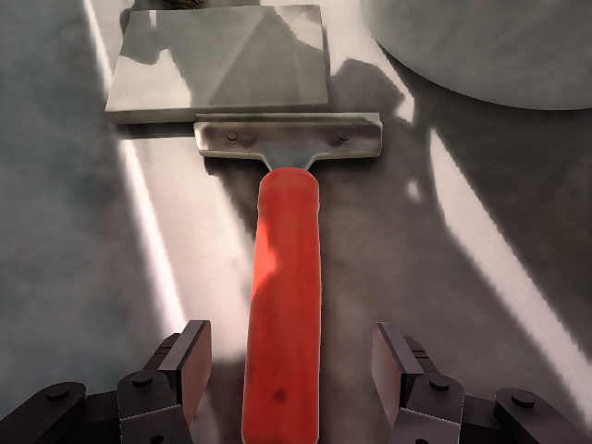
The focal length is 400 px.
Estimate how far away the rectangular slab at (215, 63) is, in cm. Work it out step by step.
Actual size ≈ 12.7 cm
Opposite edges: (115, 68), (324, 58)
Size in pixels = √((324 − 115)² + (68 − 58)²) = 209 px
Depth = focal length × actual size / size in pixels = 400 × 12.7 / 209 = 24.3 cm
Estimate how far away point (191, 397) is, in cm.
12.1
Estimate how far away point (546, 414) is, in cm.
9.3
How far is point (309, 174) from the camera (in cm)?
19.6
